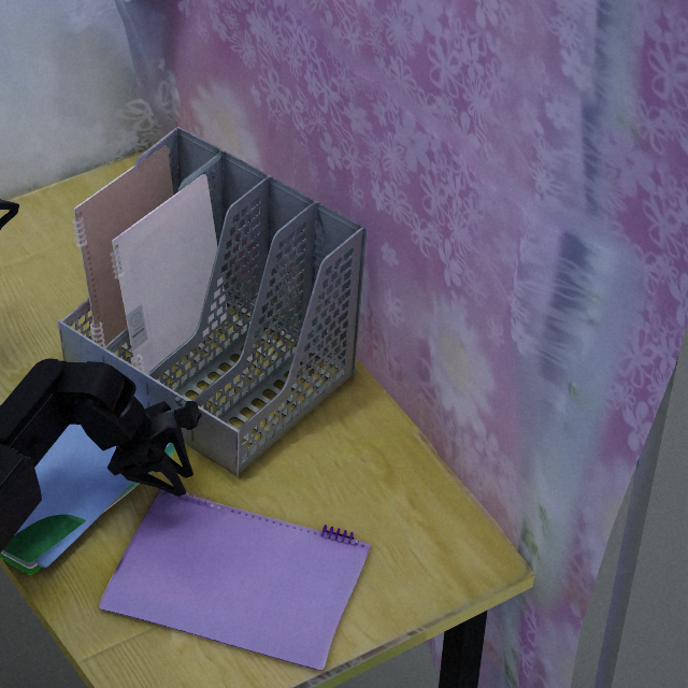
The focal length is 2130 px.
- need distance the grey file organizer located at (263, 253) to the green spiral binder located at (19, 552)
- 55cm.
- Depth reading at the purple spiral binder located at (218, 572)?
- 273cm.
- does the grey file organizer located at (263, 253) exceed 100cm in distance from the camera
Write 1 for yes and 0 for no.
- 1
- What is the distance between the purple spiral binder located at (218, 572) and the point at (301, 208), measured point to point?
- 50cm.
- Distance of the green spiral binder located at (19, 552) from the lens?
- 272cm.
